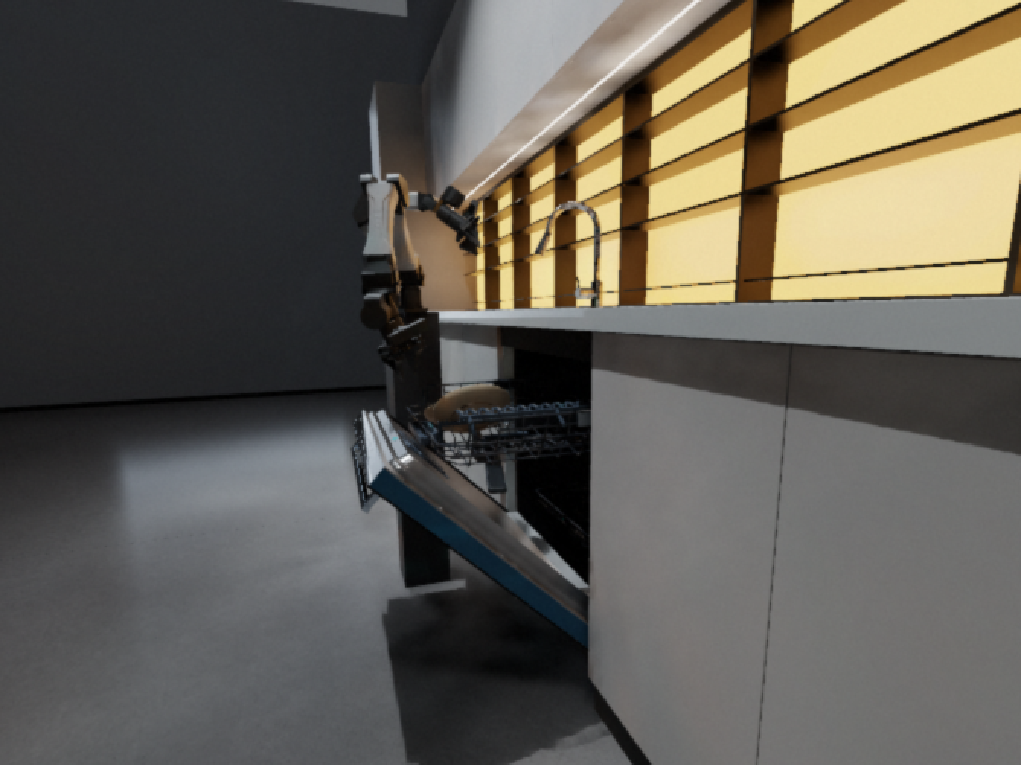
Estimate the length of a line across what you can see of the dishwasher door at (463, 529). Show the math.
Physical size ≈ 61.5 cm
Edges: (354, 444), (588, 626)
Size in the image = √((588 − 354)² + (626 − 444)²) = 296 px
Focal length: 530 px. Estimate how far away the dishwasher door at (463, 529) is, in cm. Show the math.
Distance from the camera = focal length × physical size / size in the image = 530 × 61.5 / 296 = 110.1 cm
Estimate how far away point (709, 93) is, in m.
1.501
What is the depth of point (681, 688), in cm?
79.4
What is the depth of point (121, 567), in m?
1.828
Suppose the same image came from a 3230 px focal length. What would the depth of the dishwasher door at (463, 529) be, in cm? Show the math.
Distance from the camera = focal length × physical size / size in the image = 3230 × 61.5 / 296 = 671.1 cm
